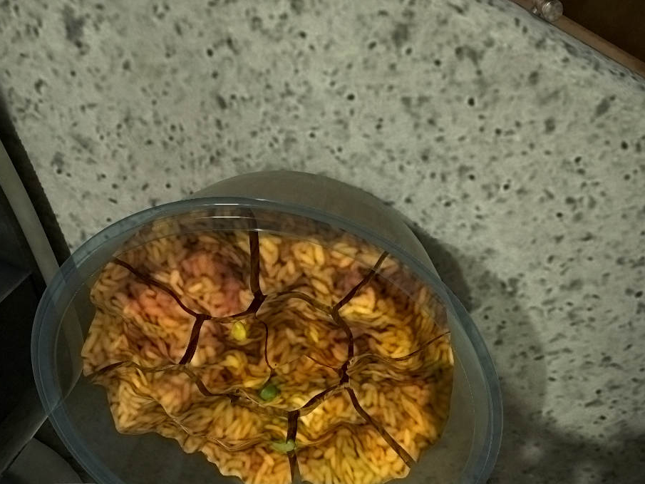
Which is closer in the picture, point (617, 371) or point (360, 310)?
point (360, 310)

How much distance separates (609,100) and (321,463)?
0.181 m

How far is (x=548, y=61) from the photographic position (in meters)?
0.222

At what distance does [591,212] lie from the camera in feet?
0.806

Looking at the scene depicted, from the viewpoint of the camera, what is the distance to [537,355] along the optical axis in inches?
11.00

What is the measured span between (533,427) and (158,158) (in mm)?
204

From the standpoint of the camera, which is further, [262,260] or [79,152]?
[79,152]

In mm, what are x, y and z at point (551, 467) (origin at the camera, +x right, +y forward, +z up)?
(108, 309, -107)

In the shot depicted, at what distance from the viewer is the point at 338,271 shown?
0.218m

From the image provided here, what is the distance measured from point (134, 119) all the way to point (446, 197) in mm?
124

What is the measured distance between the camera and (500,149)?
23.8cm

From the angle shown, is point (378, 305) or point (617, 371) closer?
point (378, 305)

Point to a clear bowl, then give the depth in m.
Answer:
(291, 210), 0.178 m

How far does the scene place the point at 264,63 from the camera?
0.234 metres

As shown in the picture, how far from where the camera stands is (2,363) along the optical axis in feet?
0.807

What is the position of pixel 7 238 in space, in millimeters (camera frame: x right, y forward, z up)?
(-126, 259, 1)

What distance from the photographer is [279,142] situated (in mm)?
247

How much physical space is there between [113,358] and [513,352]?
165 millimetres
